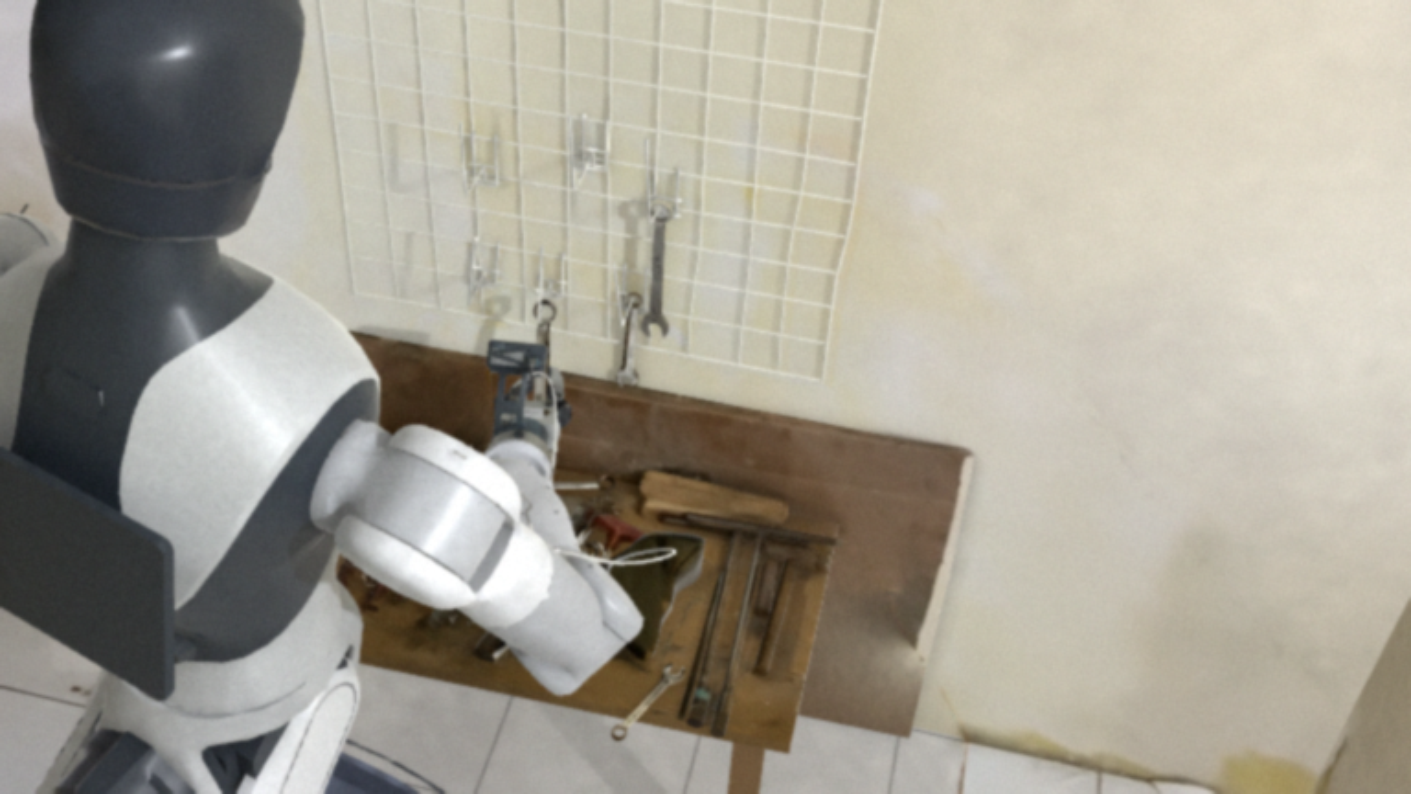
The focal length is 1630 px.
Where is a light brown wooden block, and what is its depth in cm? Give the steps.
Position in the image: (700, 497)
Endpoints: (639, 492), (784, 521)
Size in pixels = √((784 − 639)² + (521 − 492)²) = 148 px
Physical size ≈ 19.6 cm
Distance = focal length × physical size / size in pixels = 1630 × 19.6 / 148 = 215.9 cm
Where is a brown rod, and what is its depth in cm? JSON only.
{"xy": [767, 647], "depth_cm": 201.2}
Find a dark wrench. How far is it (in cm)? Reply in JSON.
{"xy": [654, 315], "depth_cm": 201.4}
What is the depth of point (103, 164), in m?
1.136
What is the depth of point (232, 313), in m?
1.263
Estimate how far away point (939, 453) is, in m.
2.110
